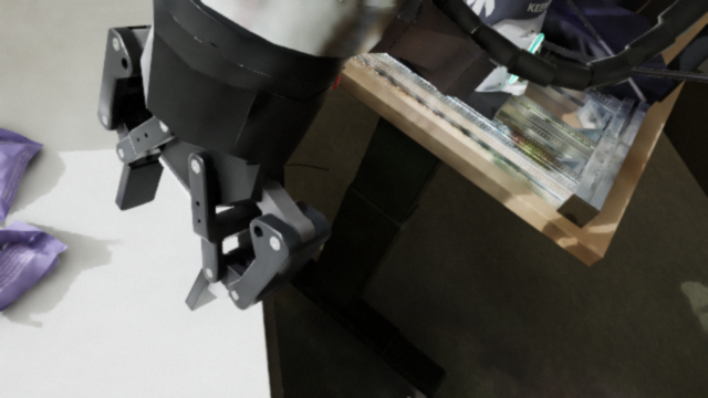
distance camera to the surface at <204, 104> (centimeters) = 18.2
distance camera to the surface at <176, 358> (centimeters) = 31.9
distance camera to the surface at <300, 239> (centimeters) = 21.1
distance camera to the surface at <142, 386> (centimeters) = 30.5
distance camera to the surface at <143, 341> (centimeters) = 32.0
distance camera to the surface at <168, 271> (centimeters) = 35.0
